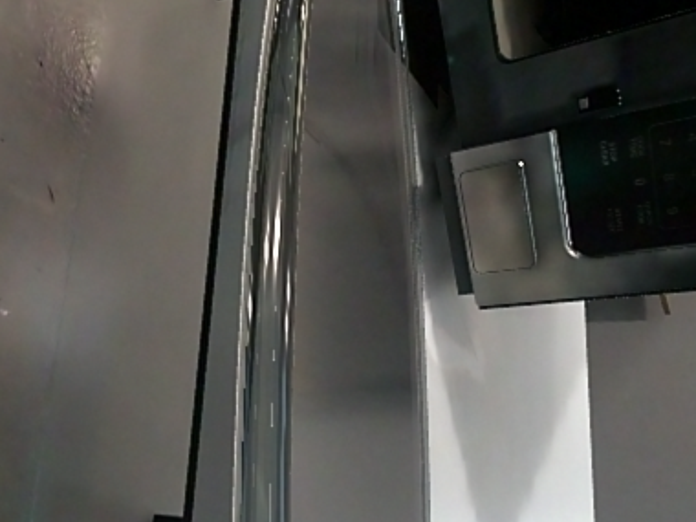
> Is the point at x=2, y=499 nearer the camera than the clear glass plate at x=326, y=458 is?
no
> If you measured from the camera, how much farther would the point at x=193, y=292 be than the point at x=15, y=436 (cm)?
Taking the point at x=15, y=436 as the reference, the point at x=193, y=292 is farther away by 44 cm.
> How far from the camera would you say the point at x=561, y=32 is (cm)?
The camera depth at the point at x=561, y=32 is 70 cm.
